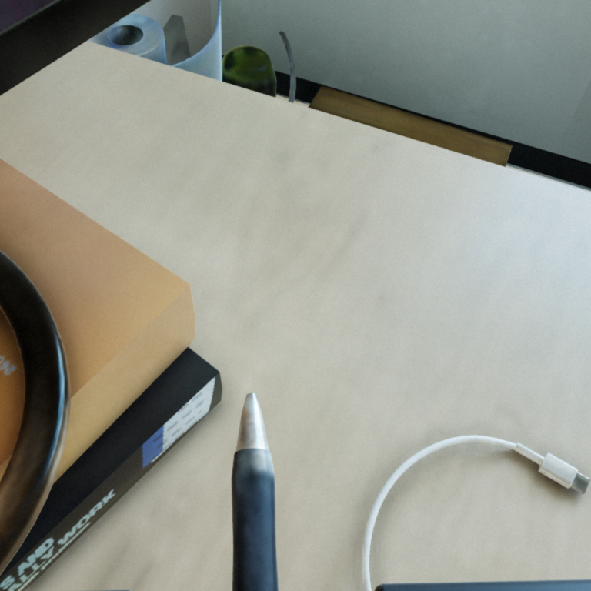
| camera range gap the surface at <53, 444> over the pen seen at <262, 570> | 72 millimetres. |
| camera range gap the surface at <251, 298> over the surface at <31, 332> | 122 millimetres. |
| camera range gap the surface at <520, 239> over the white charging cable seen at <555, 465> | 87 millimetres. |
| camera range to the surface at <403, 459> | 323 millimetres. |
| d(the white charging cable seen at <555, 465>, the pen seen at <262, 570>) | 211 millimetres. |
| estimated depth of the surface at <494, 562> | 299 millimetres. |
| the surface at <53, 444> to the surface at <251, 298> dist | 162 millimetres. |
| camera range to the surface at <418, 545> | 301 millimetres. |
